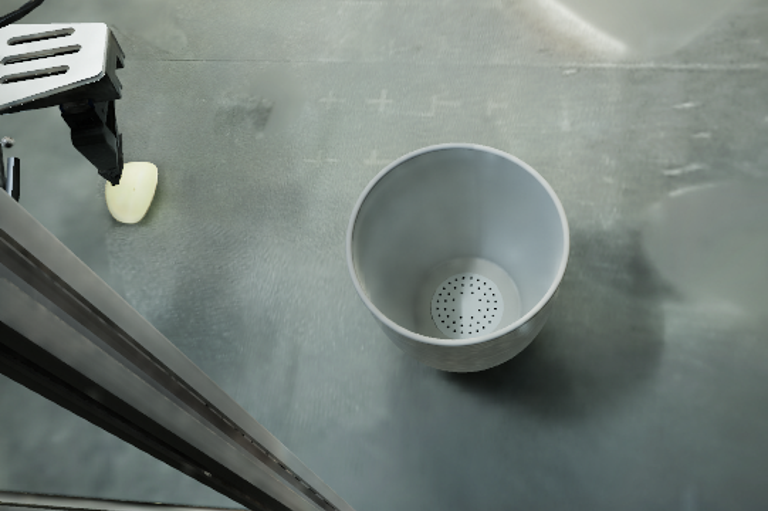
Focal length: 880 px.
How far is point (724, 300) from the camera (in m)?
0.581
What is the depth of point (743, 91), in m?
0.651
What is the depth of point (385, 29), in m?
0.698
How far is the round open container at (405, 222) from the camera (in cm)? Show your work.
Actual size ≈ 13.0 cm
Edge pixels: (418, 361), (490, 147)
Size in pixels = √((490 − 418)² + (361 − 147)²) = 226 px
Distance = focal length × actual size ÷ size in pixels = 880 × 13.0 ÷ 226 = 50.6 cm
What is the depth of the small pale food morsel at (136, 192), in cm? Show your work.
Actual size ≈ 3.5 cm
Edge pixels: (105, 192), (154, 192)
Size in pixels = 154 − 105 = 49 px
Distance = focal length × actual size ÷ size in pixels = 880 × 3.5 ÷ 49 = 62.9 cm
